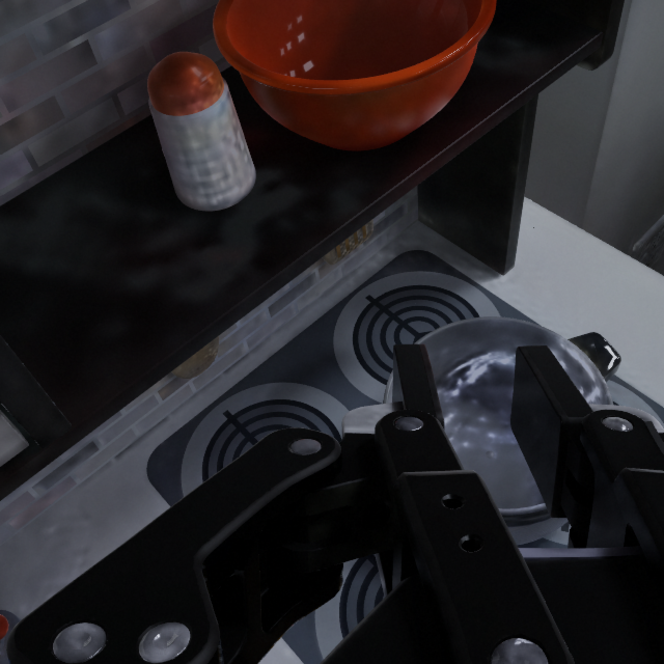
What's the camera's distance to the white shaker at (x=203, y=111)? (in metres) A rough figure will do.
Its depth is about 0.27m.
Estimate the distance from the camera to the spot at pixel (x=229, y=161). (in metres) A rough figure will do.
The depth is 0.29m.
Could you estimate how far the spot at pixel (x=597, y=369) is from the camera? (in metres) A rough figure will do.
Estimated at 0.41m.
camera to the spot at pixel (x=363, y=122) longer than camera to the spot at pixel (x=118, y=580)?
yes
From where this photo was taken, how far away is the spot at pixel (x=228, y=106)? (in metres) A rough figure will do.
It's 0.28m away.
